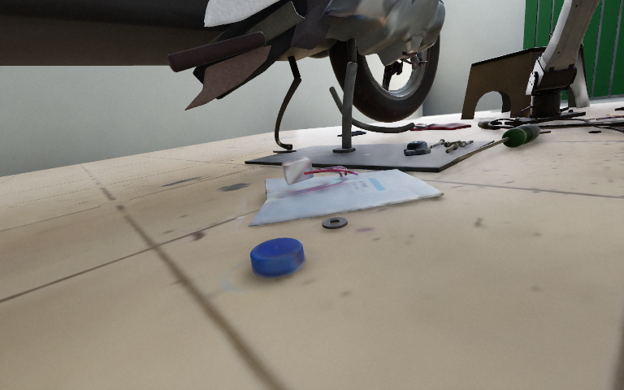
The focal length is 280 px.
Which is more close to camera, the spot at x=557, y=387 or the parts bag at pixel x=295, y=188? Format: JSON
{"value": "spot at x=557, y=387"}
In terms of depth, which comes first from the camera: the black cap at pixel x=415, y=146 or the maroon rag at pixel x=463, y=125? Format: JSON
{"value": "black cap"}
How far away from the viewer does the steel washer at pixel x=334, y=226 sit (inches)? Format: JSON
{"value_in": 9.8}
